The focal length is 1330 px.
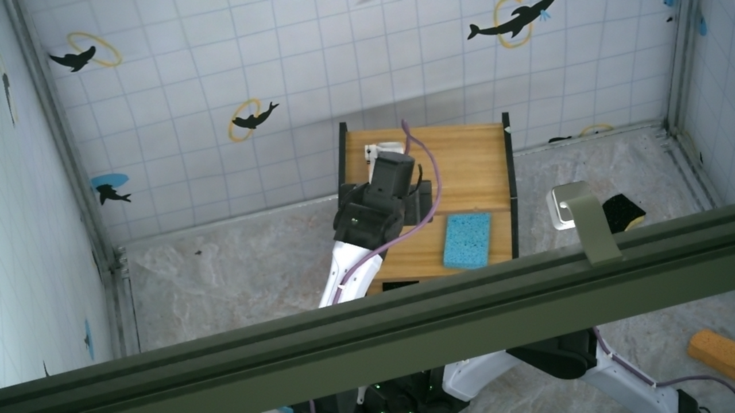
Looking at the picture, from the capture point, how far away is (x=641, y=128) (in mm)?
2753

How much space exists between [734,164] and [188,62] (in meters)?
1.060

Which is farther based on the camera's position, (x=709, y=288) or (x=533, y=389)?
(x=533, y=389)

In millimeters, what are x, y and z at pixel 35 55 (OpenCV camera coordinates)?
(-566, -257, 2265)

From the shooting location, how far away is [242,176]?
263.6cm

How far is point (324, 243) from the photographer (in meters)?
2.618

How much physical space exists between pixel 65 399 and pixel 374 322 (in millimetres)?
299

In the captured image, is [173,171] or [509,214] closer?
[509,214]

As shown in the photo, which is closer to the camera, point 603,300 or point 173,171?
point 603,300

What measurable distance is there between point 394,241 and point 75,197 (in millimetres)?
911

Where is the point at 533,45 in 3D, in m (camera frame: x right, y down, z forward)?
(0.320, -0.311, 2.568)

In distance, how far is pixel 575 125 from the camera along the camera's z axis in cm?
275.6

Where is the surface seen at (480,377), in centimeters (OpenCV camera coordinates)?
(17.9, 27.0, 209.7)

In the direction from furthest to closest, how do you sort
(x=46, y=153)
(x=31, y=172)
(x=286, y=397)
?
(x=46, y=153) → (x=31, y=172) → (x=286, y=397)

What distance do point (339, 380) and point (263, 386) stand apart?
7.8cm

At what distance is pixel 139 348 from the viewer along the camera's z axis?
2.512 metres

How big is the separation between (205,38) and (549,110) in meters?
0.751

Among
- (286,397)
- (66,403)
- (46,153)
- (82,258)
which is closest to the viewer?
(66,403)

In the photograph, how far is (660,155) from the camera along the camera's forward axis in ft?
8.854

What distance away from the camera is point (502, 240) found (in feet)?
7.736

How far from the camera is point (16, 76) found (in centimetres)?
214.0

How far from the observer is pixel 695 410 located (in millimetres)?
2132

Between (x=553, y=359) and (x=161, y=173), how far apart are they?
944 mm
